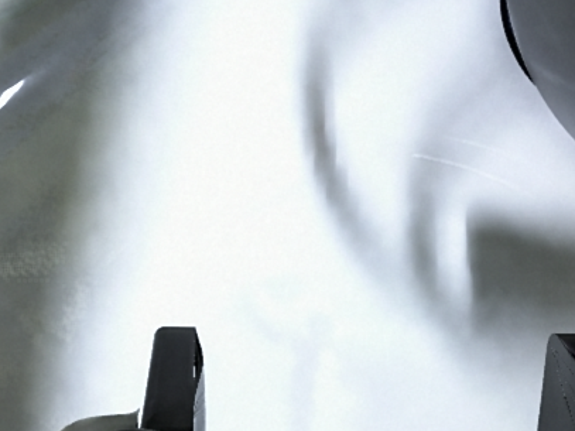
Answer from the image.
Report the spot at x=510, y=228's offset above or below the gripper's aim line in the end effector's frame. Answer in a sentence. The up/down move of the end effector in its own frame that lines it up with the spot at x=510, y=228 is 22 millimeters down.
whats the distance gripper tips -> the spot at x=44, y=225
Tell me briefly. Distance from the fingertips to the spot at x=44, y=225: 173 millimeters.
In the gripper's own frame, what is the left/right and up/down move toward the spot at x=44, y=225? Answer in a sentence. To center the spot at x=44, y=225 on the tool axis, the gripper moves 80 millimeters left and 20 millimeters down.
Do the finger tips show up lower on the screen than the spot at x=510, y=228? Yes.
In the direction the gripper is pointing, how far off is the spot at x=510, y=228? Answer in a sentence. The approach depth from the fingertips to the spot at x=510, y=228 is about 155 millimeters.
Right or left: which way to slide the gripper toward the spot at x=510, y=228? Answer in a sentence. Aligning the TCP with the spot at x=510, y=228 requires a shift to the right.
